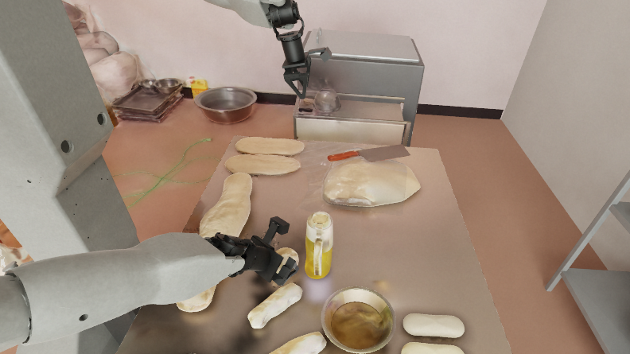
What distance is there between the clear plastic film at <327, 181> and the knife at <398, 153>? 11.7 in
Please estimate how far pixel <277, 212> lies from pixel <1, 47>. 26.4 in
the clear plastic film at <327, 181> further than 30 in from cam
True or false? true
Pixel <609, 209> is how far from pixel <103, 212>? 74.1 in
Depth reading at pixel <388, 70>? 69.8 in
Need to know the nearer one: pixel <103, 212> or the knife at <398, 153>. pixel <103, 212>
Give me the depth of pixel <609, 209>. 54.1 in
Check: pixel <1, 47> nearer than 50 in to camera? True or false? true
